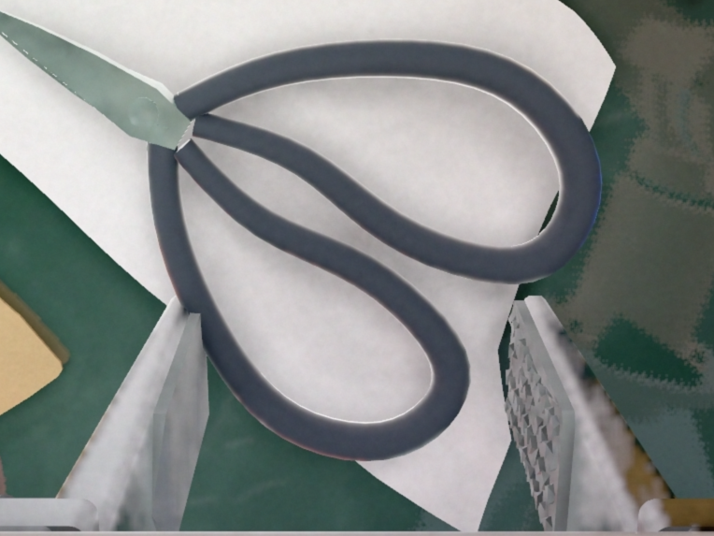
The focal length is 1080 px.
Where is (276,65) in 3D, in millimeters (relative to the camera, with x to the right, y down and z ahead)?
(-14, -35, 190)

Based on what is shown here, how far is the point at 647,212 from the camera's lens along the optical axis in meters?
0.227

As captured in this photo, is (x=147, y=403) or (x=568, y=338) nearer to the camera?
(x=147, y=403)

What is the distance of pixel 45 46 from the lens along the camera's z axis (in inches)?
7.44

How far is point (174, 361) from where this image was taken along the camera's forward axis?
183mm

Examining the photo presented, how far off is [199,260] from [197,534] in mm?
115

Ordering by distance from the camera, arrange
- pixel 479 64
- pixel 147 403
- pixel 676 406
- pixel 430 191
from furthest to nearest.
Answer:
pixel 676 406 → pixel 430 191 → pixel 479 64 → pixel 147 403

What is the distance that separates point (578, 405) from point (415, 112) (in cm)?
7.2

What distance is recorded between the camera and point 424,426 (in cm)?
21.2

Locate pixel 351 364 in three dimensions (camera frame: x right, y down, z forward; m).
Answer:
(-0.001, 0.021, 0.233)

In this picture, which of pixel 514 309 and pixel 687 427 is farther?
pixel 687 427

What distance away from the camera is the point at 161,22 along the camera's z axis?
0.670 feet

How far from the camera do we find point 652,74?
0.715 feet

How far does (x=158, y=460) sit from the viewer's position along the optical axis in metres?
0.164

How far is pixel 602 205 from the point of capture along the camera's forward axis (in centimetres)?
22.7

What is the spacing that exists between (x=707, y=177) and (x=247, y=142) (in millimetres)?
97

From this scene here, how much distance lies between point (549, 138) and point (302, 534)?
106 mm
